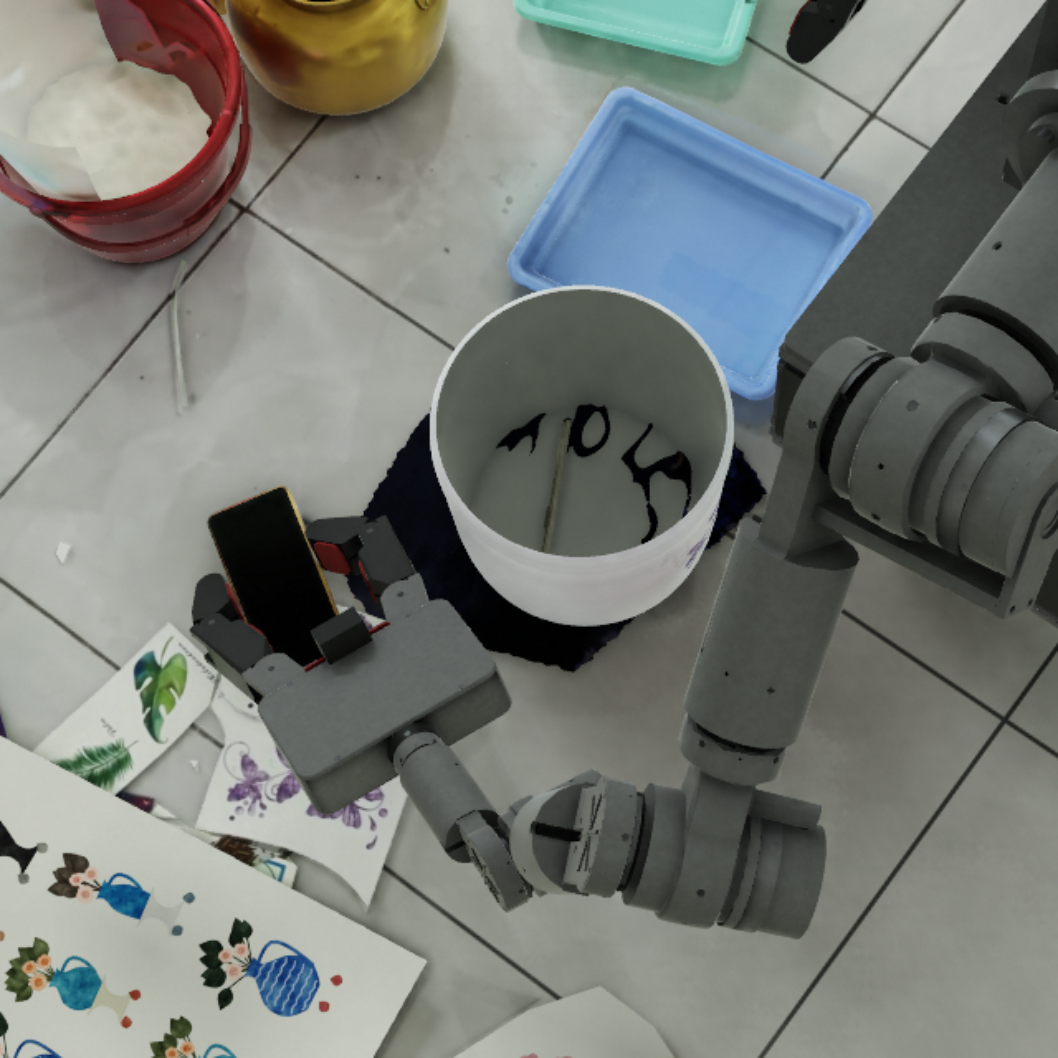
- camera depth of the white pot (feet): 7
